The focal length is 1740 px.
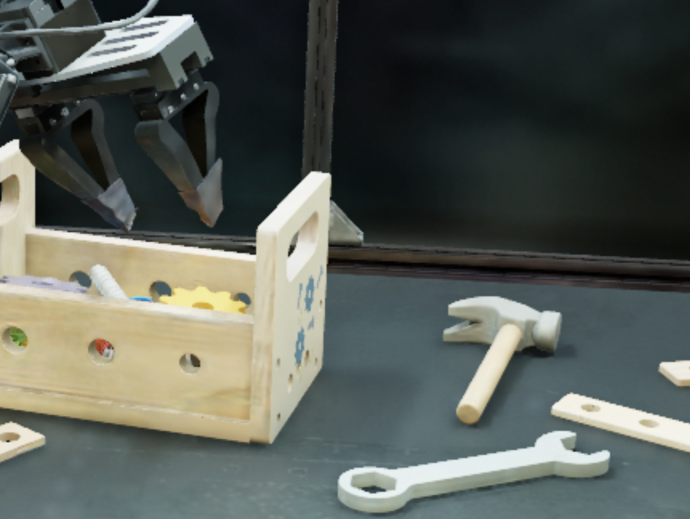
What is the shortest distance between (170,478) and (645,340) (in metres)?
0.39

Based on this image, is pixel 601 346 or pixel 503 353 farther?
pixel 601 346

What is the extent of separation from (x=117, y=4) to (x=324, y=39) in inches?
5.94

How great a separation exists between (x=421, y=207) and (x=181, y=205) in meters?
0.18

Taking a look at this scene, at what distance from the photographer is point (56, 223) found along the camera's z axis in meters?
1.30

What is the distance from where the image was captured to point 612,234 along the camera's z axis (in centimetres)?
129.9

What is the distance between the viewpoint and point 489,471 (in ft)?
3.11

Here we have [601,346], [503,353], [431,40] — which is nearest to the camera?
[503,353]

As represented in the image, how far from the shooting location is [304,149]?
1.25m

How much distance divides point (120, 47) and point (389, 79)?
14.13 inches

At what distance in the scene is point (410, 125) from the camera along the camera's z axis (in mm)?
1273

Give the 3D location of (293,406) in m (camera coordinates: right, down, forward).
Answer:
(-0.031, 0.087, 1.035)

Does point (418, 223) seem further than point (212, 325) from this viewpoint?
Yes

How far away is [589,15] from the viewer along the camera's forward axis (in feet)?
4.09

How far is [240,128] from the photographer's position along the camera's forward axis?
1276 millimetres

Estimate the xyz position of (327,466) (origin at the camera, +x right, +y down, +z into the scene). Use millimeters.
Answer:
(-10, 115, 965)

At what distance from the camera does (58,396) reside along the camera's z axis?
100.7 cm
